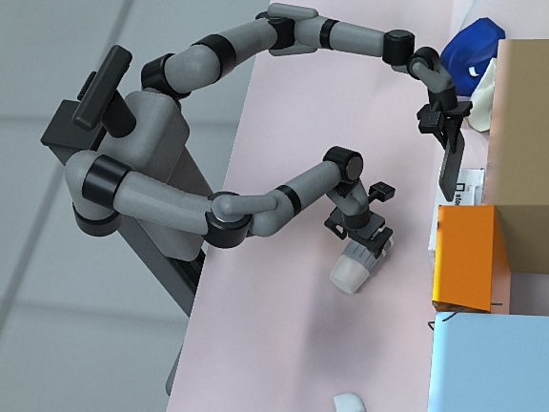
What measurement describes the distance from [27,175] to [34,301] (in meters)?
0.575

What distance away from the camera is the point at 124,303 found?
9.903 ft

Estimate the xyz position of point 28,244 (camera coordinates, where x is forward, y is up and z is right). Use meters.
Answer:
(3.267, -0.142, -0.907)

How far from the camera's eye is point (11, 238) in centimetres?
330.3

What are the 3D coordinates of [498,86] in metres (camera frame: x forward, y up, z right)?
(1.813, 0.242, 0.454)

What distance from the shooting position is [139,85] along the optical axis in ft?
11.620

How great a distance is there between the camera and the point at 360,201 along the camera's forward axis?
5.933 feet

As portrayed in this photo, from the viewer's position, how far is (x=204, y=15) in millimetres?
3651

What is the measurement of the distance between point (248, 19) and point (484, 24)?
153.3cm

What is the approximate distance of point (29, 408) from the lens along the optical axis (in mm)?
2904

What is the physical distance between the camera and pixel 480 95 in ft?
6.931

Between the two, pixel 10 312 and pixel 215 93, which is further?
pixel 215 93

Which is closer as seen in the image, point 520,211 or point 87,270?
point 520,211

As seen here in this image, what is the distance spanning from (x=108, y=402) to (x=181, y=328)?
1.081 feet

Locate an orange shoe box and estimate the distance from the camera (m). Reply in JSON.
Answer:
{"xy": [483, 263], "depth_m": 1.617}

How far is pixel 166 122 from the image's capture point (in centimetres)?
173.7

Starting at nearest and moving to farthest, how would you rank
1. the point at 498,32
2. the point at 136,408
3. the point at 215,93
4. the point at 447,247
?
the point at 447,247 → the point at 498,32 → the point at 136,408 → the point at 215,93

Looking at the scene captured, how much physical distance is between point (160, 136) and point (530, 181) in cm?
70.7

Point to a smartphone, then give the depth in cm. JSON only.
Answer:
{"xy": [449, 178], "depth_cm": 185.6}
